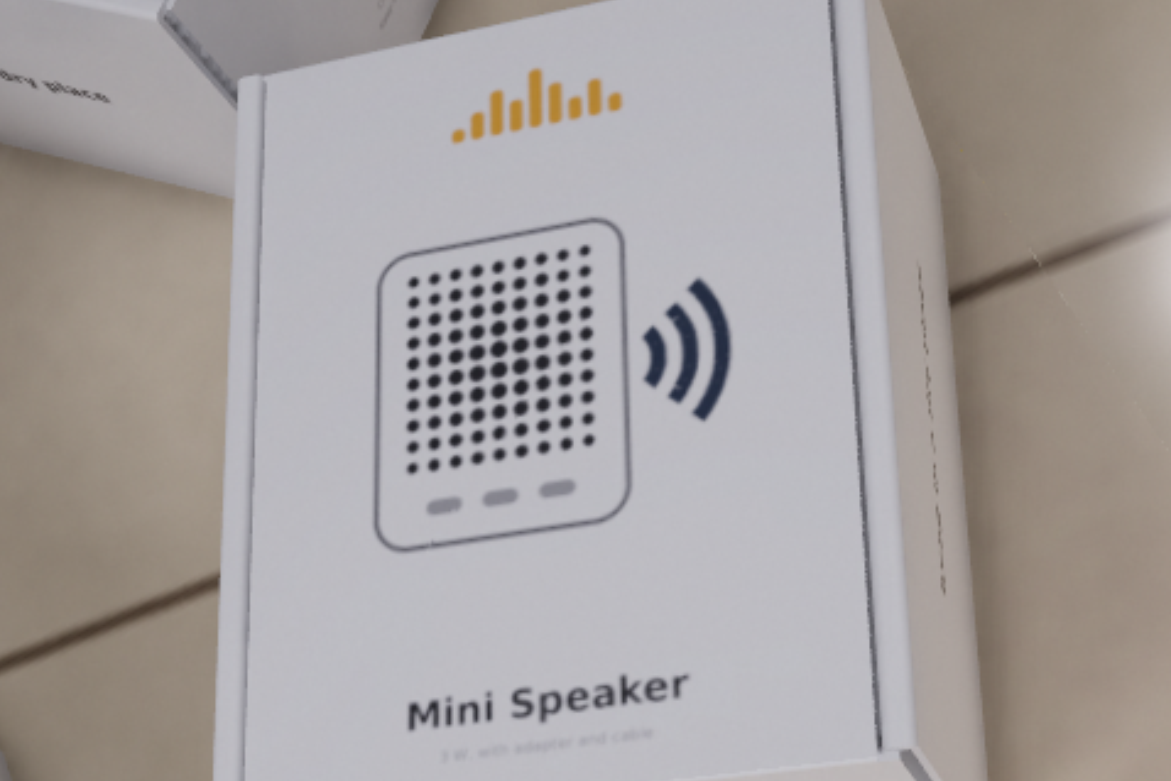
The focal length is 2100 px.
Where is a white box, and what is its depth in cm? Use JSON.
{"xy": [709, 613], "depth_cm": 36.3}
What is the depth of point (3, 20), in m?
0.473
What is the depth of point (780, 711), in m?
0.354
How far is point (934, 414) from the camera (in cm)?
41.5
